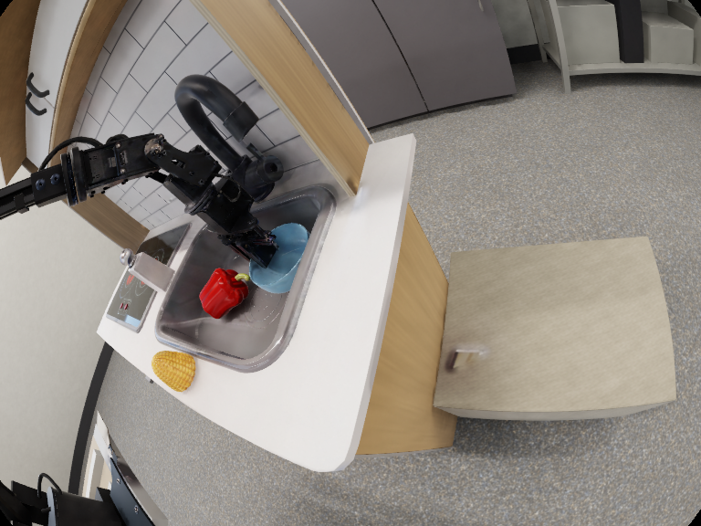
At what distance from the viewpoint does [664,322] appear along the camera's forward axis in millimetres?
255

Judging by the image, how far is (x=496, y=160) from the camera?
3.050 ft

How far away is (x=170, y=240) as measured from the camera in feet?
1.536

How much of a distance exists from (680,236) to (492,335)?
0.719m

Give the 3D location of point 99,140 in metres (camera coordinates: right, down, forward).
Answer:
(-0.447, -0.219, 0.359)

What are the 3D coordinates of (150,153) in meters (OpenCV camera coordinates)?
(-0.165, -0.090, 0.193)

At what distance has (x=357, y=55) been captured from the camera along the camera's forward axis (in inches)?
41.70

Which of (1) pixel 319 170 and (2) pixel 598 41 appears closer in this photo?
(1) pixel 319 170

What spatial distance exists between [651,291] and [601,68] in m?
1.162

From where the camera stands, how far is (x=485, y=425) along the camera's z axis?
0.541 metres

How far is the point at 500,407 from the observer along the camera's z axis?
34.6 centimetres

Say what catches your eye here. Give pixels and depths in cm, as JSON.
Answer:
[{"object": "red bell pepper", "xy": [224, 289], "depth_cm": 33.5}, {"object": "black faucet", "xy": [267, 164], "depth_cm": 31.2}, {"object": "yellow corn", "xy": [169, 370], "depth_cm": 22.1}, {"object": "shaker", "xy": [153, 279], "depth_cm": 35.3}]

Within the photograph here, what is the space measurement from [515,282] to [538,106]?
1.027m

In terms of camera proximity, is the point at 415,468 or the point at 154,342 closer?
the point at 154,342

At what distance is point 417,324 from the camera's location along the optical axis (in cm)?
36.3

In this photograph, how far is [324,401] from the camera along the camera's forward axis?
16.6 centimetres

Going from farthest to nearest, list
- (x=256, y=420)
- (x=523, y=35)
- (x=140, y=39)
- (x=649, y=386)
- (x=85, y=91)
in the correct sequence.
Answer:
(x=523, y=35) → (x=85, y=91) → (x=649, y=386) → (x=140, y=39) → (x=256, y=420)

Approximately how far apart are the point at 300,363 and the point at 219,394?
0.088 meters
